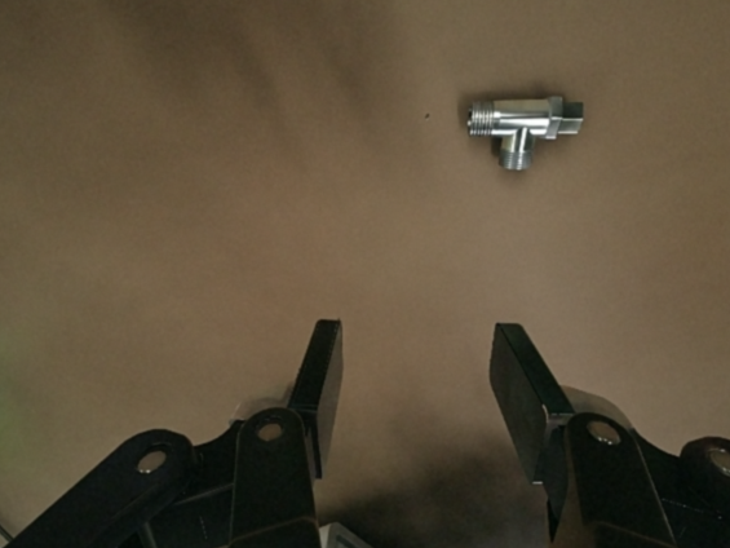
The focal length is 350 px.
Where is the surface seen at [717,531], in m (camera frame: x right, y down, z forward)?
(0.058, 0.042, 0.056)

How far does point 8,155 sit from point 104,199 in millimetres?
63

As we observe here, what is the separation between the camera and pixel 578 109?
0.176 metres

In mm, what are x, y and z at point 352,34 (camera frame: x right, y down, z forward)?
(-6, -132, 190)

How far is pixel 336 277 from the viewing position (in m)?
0.266

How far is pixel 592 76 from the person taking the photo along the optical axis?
18.4cm

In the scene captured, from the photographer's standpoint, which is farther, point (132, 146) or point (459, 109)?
point (132, 146)

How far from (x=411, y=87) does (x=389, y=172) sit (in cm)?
5.1

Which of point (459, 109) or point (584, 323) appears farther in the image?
point (584, 323)

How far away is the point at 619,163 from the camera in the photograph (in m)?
0.203

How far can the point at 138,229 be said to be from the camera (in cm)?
26.6

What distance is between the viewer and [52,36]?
0.690 ft

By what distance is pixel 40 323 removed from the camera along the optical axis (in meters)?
0.323

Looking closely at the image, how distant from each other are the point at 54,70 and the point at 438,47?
0.744 feet

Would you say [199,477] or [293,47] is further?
[293,47]

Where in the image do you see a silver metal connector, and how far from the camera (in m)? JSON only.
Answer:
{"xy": [521, 128], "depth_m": 0.183}

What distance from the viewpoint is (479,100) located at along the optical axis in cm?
19.7

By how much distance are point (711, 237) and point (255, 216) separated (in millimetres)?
306
